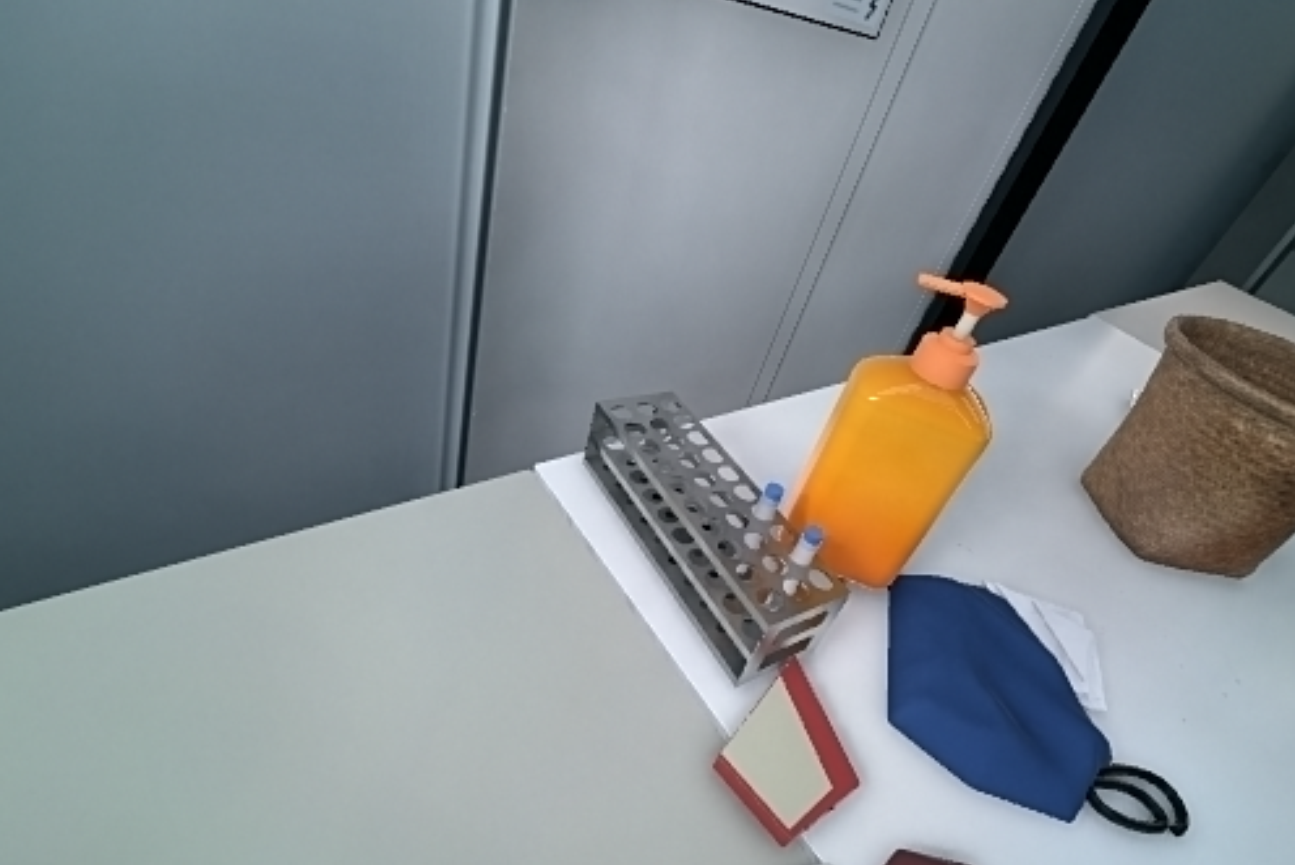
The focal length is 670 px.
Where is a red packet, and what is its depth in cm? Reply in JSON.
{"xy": [787, 798], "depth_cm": 44.3}
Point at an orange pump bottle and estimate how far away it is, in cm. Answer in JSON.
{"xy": [909, 414], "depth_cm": 52.5}
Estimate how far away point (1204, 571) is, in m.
0.81
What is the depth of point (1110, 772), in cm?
53.9
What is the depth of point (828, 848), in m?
0.44
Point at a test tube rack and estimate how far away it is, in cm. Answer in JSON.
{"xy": [750, 591], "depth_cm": 49.0}
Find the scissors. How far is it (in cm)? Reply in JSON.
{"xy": [1184, 824], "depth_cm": 51.9}
